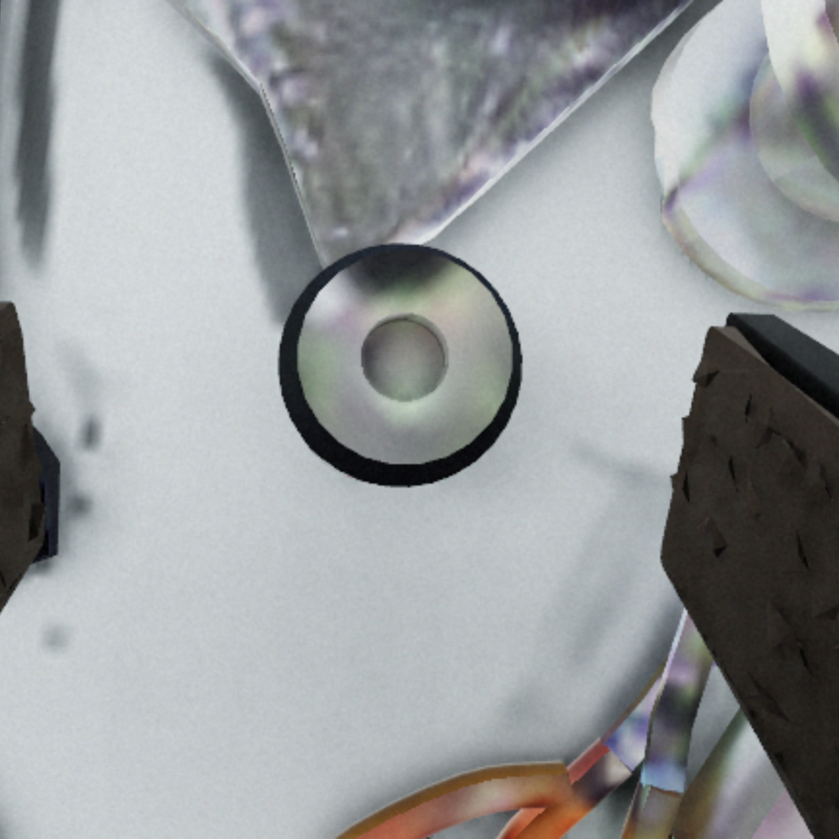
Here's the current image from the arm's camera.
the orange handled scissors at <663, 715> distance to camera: 20.0 cm
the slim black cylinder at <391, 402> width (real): 3.4 cm
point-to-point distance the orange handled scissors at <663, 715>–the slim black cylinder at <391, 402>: 13.0 cm
